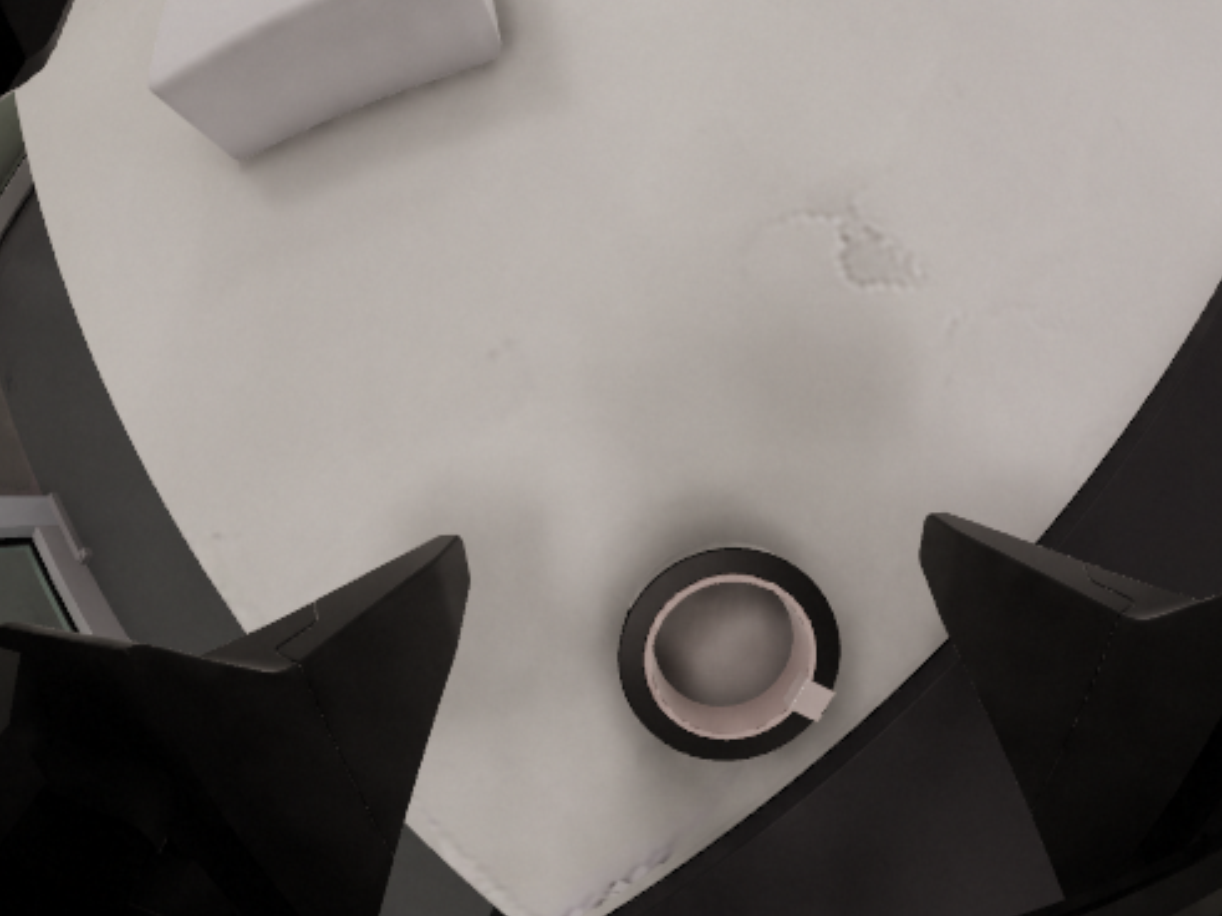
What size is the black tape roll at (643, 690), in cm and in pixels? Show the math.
True size ≈ 5.4 cm
Edge pixels: (619, 636), (838, 667)
Size in the image = sqrt((838 - 619)^2 + (667 - 636)^2) = 221 px
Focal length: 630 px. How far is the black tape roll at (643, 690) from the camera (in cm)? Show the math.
Depth = focal length * true size / size in the image = 630 * 5.4 / 221 = 15.4 cm
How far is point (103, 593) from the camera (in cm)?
91.0
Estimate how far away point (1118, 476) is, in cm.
15.5
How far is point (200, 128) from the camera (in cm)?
14.4
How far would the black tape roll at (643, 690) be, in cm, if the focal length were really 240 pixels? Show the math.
Depth = focal length * true size / size in the image = 240 * 5.4 / 221 = 5.9 cm
